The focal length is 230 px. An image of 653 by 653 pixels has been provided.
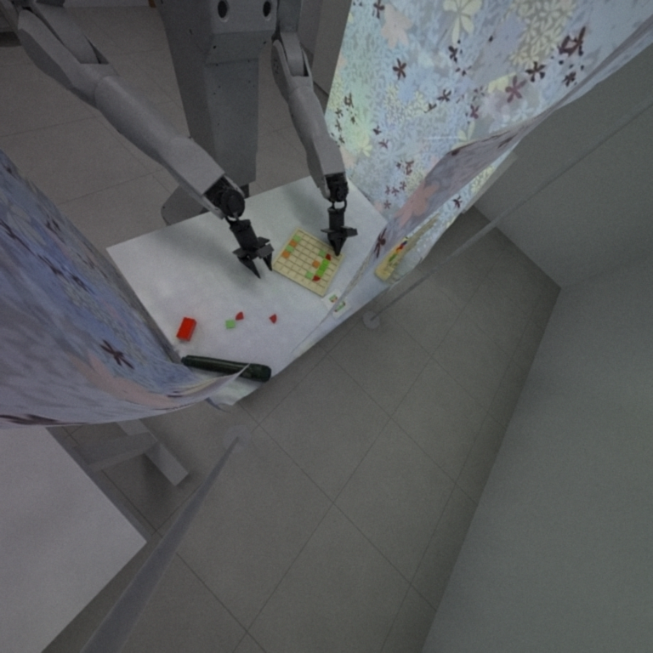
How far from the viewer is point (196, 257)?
757 mm

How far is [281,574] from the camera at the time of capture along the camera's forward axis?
111.6cm

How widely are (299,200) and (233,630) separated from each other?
189.4 cm

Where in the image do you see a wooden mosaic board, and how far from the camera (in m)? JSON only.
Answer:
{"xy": [297, 261], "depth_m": 0.856}

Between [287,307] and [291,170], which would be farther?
[291,170]

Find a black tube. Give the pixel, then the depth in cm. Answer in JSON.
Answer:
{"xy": [209, 364], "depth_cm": 62.6}

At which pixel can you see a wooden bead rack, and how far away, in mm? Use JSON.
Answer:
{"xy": [383, 274], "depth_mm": 931}

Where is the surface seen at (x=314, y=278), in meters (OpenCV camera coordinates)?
(-0.046, -0.178, 0.848)

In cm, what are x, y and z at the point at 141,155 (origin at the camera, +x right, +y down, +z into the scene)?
(-134.3, -124.5, 166.6)

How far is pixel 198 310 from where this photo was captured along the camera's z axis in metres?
0.70

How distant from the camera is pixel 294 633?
1.06 metres

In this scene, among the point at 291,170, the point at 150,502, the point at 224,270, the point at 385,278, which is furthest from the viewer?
the point at 291,170

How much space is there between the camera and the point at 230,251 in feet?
2.62

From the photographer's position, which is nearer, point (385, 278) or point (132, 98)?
point (132, 98)

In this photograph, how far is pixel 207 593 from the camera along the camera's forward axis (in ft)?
3.36

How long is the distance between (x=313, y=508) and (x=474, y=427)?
4.187 feet

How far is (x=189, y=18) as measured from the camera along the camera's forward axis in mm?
519

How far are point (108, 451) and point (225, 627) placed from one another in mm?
976

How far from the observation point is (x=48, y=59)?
469 mm

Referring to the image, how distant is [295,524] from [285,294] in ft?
3.97
